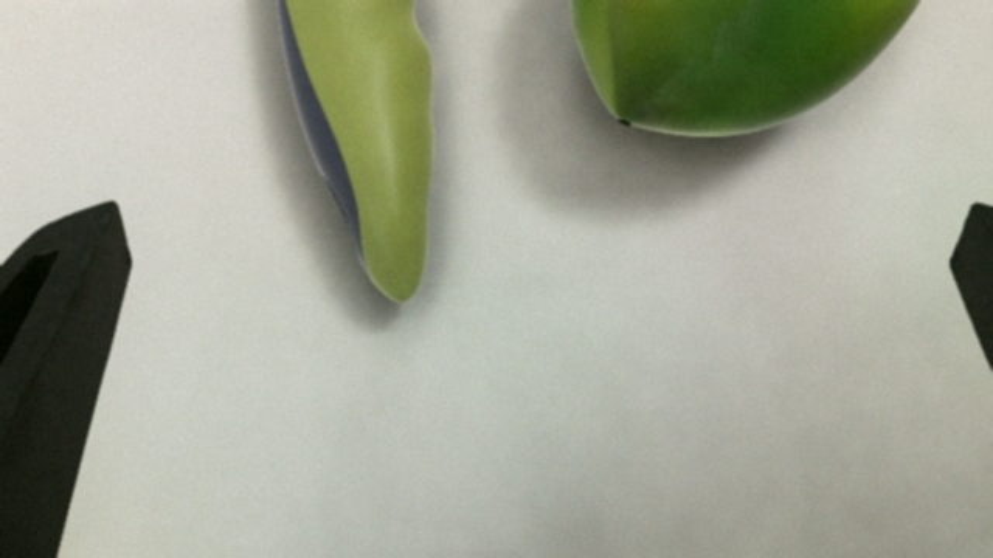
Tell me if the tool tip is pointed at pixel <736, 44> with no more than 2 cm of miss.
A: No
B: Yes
A: No
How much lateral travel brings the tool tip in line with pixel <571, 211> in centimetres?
Right: 1.3 cm
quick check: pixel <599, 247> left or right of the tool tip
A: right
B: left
A: right
